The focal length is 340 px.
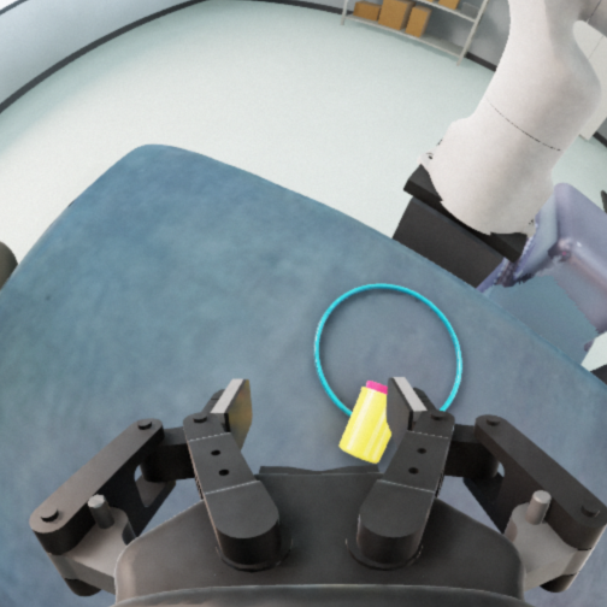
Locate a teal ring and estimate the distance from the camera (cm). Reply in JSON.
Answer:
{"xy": [424, 300], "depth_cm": 33.1}

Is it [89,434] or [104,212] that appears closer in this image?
[89,434]

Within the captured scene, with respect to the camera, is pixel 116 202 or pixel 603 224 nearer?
pixel 116 202

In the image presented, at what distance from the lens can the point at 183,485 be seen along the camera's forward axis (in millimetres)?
237

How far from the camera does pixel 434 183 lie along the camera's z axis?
399 millimetres

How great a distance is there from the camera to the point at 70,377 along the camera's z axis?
0.269 meters

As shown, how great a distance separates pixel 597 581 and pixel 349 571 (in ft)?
1.490

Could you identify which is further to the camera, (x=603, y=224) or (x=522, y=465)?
(x=603, y=224)

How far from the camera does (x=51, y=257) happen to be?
0.329 m

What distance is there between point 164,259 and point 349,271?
0.625 ft

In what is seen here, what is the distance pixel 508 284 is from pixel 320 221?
36.8 cm

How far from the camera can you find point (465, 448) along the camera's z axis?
9.3 centimetres

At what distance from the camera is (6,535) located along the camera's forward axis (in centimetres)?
18.6

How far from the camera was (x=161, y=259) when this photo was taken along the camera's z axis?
13.17 inches

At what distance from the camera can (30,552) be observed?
0.184m

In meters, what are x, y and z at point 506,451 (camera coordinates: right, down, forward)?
(0.057, 0.039, 0.077)

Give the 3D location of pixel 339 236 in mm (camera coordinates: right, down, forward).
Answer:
(38, -72, 365)

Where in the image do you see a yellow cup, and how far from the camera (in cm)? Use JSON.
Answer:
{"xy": [364, 424], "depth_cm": 23.8}

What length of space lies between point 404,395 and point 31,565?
0.359 meters
